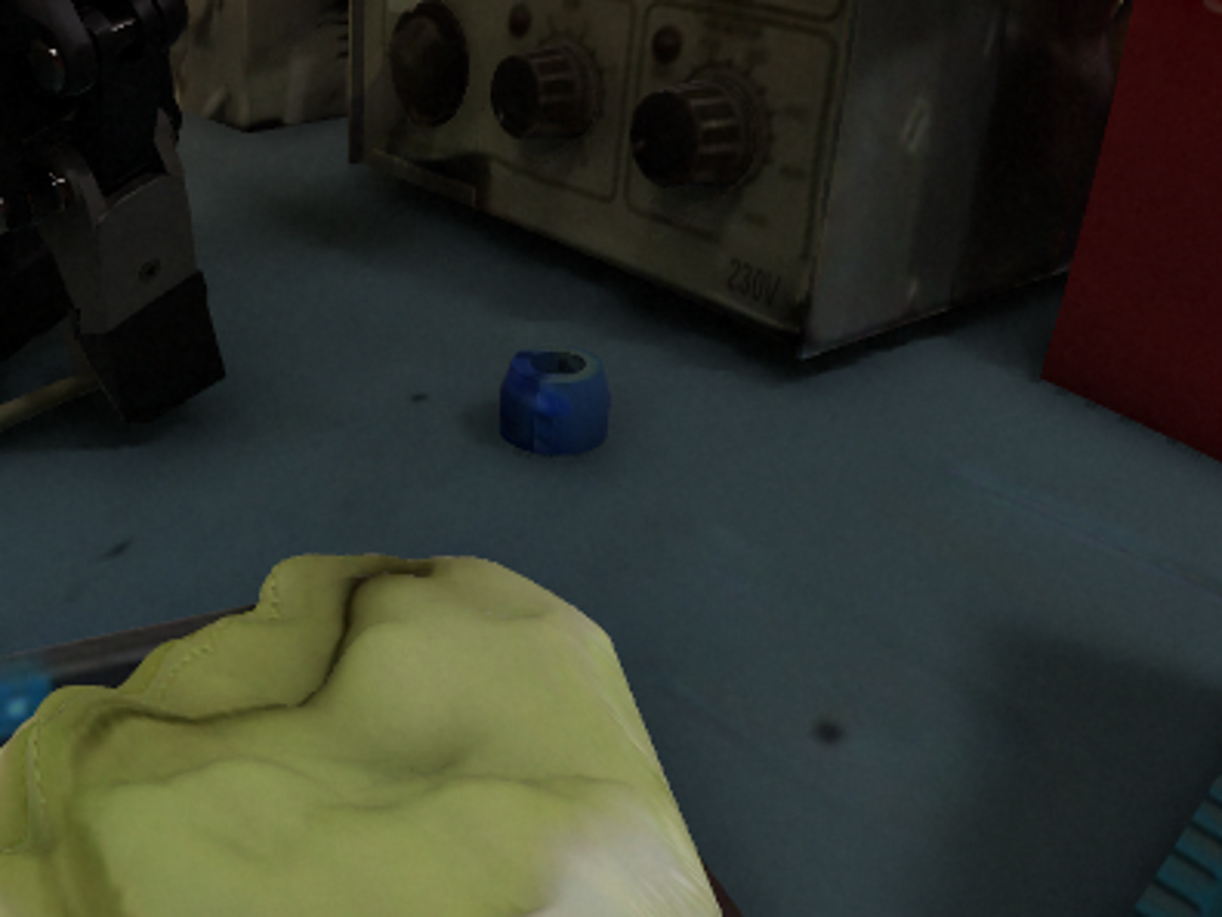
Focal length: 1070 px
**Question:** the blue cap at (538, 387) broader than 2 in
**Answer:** No.

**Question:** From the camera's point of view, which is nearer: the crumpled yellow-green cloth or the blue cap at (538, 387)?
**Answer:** Should be the crumpled yellow-green cloth.

